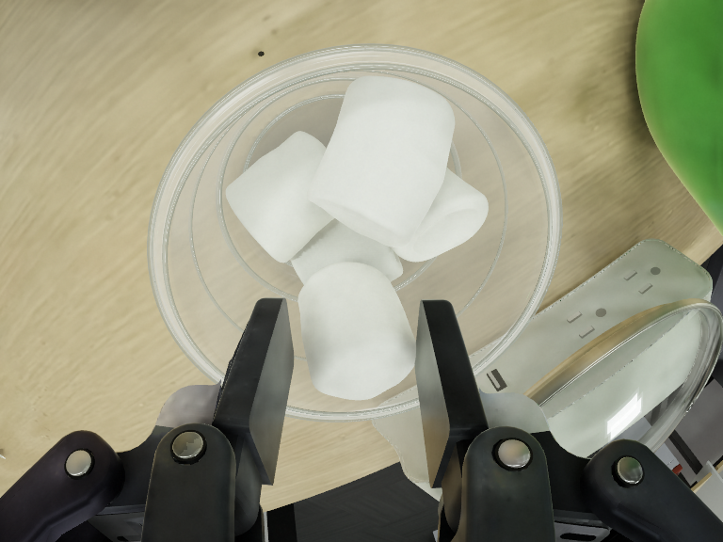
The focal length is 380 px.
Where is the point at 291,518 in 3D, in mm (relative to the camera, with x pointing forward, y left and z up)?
(1436, 320, -1126)

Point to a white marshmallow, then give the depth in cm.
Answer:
(362,179), 7.0 cm

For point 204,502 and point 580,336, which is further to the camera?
point 580,336

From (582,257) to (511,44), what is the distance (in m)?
0.109

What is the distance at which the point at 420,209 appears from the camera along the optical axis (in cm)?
7.6

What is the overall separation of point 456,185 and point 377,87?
0.117 feet

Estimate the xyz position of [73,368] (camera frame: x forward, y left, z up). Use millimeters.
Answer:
(146, 145, -49)

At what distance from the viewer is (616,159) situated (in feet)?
0.466

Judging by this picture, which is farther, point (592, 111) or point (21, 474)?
point (21, 474)

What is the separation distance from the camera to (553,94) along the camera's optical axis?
0.123m

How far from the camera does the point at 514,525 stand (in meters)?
0.036

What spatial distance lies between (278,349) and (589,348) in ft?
0.323

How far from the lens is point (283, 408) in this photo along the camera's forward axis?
0.079m

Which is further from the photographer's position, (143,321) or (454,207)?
(143,321)

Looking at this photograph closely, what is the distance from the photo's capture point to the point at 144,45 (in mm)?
91

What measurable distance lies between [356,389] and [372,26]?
109mm

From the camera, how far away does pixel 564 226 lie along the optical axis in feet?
0.509

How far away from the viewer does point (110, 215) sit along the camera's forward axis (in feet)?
0.381
